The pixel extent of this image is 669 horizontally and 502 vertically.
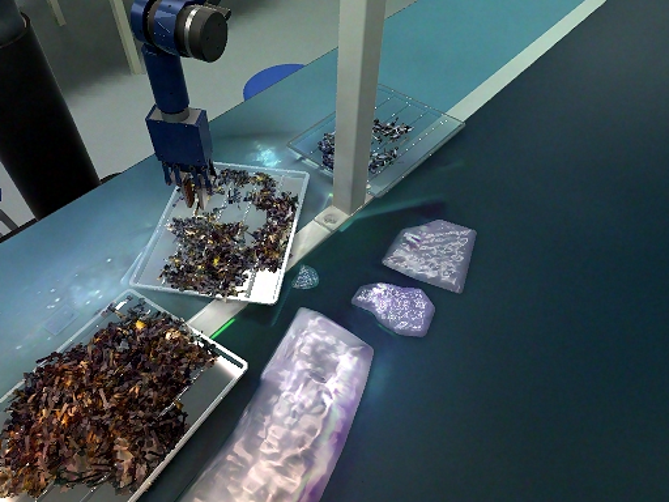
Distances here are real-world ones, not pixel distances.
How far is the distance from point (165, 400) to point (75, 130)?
64.9 cm

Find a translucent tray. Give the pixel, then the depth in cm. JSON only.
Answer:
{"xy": [149, 259], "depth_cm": 85.4}

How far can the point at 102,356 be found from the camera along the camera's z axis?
0.736 meters

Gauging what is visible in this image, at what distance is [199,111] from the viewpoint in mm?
781

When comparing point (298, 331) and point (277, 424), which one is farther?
point (298, 331)

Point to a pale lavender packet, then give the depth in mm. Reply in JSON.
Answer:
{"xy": [447, 267], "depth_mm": 854}

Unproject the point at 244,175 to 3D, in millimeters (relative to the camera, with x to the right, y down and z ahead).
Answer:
(-169, -142, 974)

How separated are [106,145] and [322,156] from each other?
1.512 meters

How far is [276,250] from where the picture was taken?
0.845 meters

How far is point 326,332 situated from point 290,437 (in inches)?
6.34

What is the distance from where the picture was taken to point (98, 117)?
90.36 inches

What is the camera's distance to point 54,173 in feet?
3.404

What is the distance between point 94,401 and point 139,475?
0.114m

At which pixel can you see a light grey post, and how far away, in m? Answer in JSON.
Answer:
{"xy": [352, 66], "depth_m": 0.705}

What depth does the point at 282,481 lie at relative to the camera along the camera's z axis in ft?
2.071

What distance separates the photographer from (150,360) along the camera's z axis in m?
0.722

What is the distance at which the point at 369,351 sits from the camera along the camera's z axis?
756 millimetres

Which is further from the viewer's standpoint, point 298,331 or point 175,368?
point 298,331

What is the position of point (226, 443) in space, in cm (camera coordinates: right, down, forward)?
(-13.9, 24.8, 66.3)

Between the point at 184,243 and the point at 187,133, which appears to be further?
the point at 184,243
